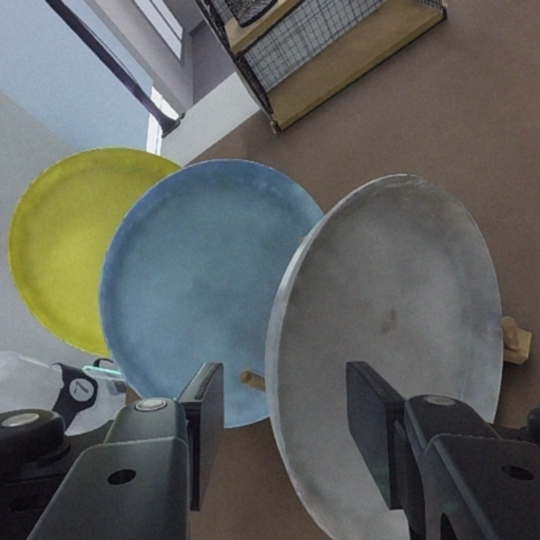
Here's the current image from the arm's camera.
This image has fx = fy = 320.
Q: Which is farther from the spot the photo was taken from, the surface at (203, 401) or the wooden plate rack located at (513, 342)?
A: wooden plate rack located at (513, 342)
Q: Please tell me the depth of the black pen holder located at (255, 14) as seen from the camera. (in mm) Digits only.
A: 474
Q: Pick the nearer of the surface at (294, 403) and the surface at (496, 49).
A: surface at (294, 403)
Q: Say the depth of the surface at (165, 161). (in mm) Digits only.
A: 300
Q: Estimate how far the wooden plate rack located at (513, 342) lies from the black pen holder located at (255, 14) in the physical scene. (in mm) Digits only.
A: 528
